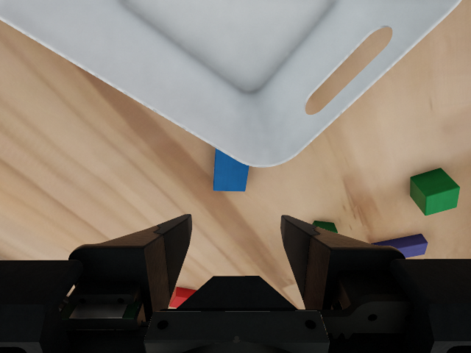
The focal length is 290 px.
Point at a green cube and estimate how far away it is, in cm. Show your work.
Position in the image: (430, 185)
Edge pixels: (429, 171), (440, 211)
Size in the image = sqrt((440 - 429)^2 + (211 - 171)^2) = 41 px
Actual size ≈ 4.1 cm
Distance = focal length * actual size / size in the image = 290 * 4.1 / 41 = 29.0 cm
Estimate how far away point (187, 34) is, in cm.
19.6
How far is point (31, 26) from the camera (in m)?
0.120
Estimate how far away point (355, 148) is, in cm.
26.8
